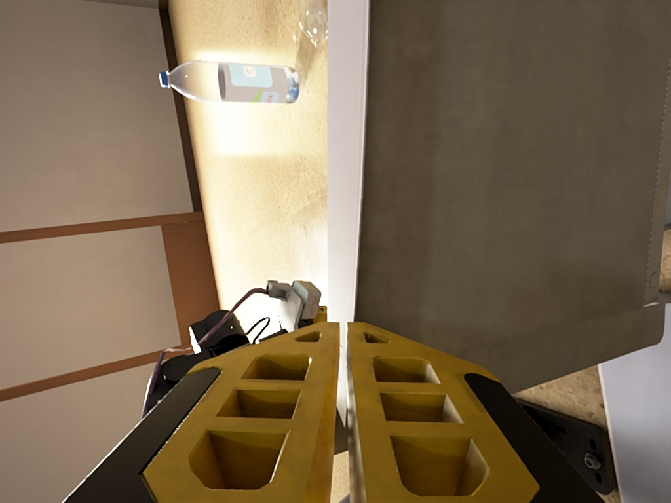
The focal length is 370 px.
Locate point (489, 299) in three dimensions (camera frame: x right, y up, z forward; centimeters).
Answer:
(6.5, -2.0, 15.4)

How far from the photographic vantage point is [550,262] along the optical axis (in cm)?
17.1

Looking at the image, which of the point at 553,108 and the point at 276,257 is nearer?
the point at 553,108

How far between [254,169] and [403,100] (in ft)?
4.581

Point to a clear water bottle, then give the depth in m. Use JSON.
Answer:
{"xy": [281, 80], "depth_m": 0.894}

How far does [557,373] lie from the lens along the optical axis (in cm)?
17.9

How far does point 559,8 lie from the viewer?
0.506ft

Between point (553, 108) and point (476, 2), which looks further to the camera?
point (553, 108)

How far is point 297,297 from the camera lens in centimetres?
47.9

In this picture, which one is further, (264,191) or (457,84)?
(264,191)

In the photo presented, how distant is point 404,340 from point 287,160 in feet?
3.512

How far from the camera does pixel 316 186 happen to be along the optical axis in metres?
0.934

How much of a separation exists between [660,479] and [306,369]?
1.340ft

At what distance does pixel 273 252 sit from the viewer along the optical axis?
138.9 centimetres

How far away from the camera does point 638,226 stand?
203mm

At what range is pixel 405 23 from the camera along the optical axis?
0.120m

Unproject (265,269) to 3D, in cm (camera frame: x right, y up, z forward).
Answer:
(-29.6, -7.6, 154.7)

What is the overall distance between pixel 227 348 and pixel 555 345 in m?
0.431
